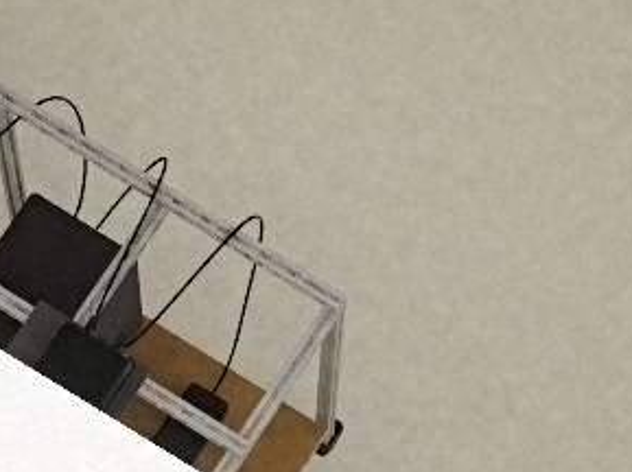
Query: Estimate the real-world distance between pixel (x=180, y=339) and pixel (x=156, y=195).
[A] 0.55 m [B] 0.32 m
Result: [A] 0.55 m
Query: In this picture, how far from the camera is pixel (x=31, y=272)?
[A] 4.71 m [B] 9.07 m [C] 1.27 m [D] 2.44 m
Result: [A] 4.71 m
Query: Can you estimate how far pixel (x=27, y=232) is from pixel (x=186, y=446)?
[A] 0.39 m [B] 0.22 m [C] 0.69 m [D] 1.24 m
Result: [A] 0.39 m
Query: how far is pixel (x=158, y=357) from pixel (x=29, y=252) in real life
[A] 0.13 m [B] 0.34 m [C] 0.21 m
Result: [B] 0.34 m
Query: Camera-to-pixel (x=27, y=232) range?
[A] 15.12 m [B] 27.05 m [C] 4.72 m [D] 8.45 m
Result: [C] 4.72 m
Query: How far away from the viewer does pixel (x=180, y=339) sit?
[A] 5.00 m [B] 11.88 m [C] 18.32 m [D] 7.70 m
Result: [A] 5.00 m
